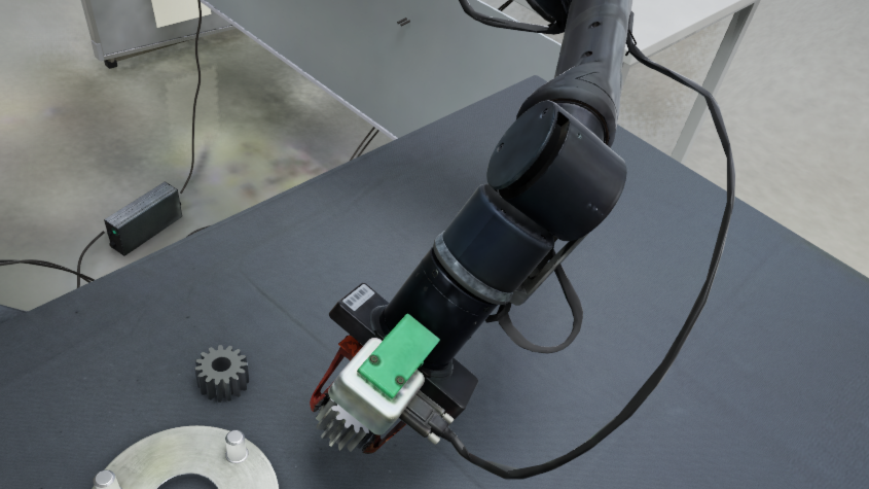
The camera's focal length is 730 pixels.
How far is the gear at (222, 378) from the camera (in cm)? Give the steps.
Actual size ~ 4.4 cm
Edges: (218, 347), (226, 399)
Size in the image = sqrt((226 - 218)**2 + (399 - 347)**2) = 53 px
Distance from the camera = focal length * actual size / size in the image = 730 * 4.4 / 53 = 60.6 cm
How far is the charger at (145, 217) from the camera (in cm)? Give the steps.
Actual size ~ 21.1 cm
Edges: (110, 240), (178, 197)
Size in the image = sqrt((178 - 110)**2 + (240 - 197)**2) = 80 px
Distance from the camera = focal length * actual size / size in the image = 730 * 21.1 / 80 = 192.5 cm
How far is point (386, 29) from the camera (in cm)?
158.7
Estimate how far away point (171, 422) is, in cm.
59.6
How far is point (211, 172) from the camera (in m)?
2.172
